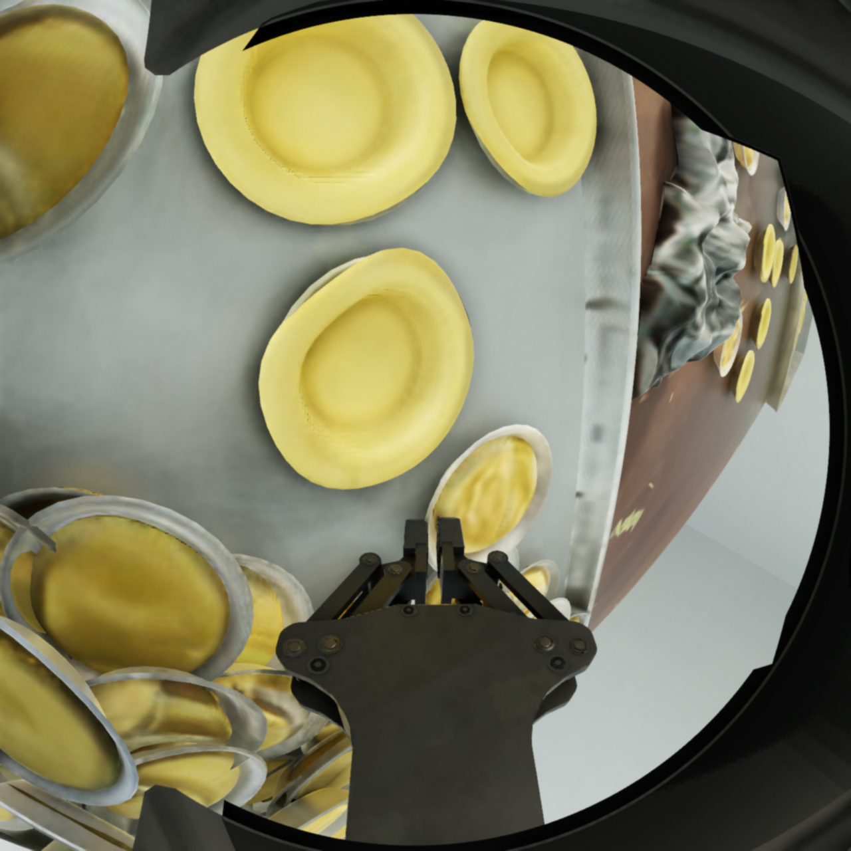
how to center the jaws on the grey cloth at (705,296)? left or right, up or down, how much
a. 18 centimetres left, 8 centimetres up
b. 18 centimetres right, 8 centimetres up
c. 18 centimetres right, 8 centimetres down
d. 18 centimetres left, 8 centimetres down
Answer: b
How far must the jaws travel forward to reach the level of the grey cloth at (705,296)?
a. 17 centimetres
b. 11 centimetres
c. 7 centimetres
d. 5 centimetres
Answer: b
